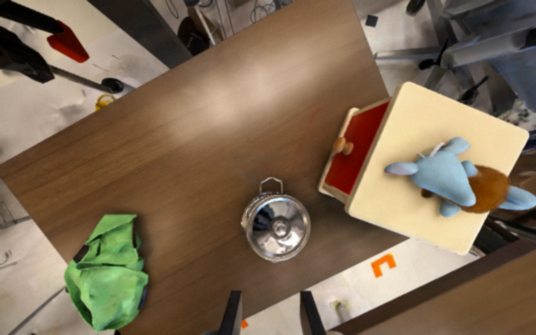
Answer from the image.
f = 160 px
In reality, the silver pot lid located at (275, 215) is 9.8 cm wide.
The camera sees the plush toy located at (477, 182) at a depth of 14.5 cm.
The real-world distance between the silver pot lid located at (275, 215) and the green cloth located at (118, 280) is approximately 28.2 cm.
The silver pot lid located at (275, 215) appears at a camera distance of 24.5 cm.
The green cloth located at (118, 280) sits 27.2 cm from the camera.
